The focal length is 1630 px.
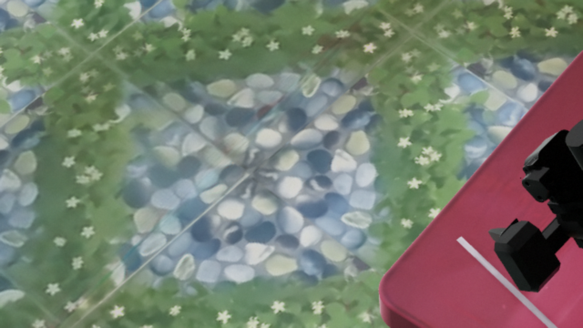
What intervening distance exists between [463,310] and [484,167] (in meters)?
0.211

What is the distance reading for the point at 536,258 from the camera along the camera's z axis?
155.3 cm

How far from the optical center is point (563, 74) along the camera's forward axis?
6.967ft

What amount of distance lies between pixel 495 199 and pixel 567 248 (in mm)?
112

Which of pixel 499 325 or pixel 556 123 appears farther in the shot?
pixel 556 123

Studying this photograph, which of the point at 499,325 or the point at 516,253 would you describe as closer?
the point at 516,253

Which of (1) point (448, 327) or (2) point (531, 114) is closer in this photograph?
(1) point (448, 327)

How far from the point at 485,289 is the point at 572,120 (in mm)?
277

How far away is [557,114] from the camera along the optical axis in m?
2.085

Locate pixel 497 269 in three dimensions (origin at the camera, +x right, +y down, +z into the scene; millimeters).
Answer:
(247, 126, 1956)

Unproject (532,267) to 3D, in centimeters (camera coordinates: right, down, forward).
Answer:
(22.9, 9.8, 155.0)

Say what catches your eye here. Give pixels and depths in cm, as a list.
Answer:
- white strip (475, 253): 196.9 cm

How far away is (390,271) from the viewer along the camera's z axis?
6.458 feet

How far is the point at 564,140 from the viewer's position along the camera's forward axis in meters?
1.549

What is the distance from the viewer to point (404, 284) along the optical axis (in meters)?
1.956

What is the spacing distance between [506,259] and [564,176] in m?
0.096

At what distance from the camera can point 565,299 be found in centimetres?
192.2

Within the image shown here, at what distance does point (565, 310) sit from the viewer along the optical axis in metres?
1.914
